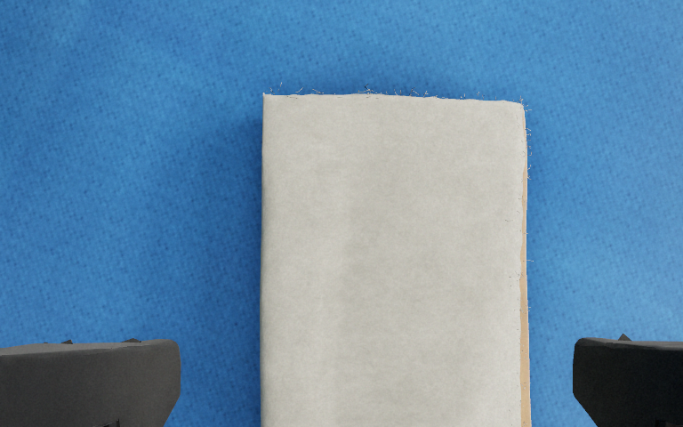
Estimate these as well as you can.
To get the tool pointing straight at the point at (429, 59), which way do I go and by how much? Round it. Tell me briefly.

2cm to the right and 6cm up in the gripper frame.

How far from the tips of my gripper is the point at (106, 6)? Round it. Tell me briefly.

That's about 12cm.

Sideways distance, fingertips to the point at (117, 90)? Round it. Tell me briefly.

Roughly 7cm to the left for the point at (117, 90).

Robot, how far forward along the gripper's pointing direction is the point at (429, 59) from your fingertips? Round it. Tell me briefly.

The point at (429, 59): 7cm.

Forward gap along the tool axis between gripper tips and the point at (117, 90)? Round it. Tell me briefly.

Approx. 7cm.

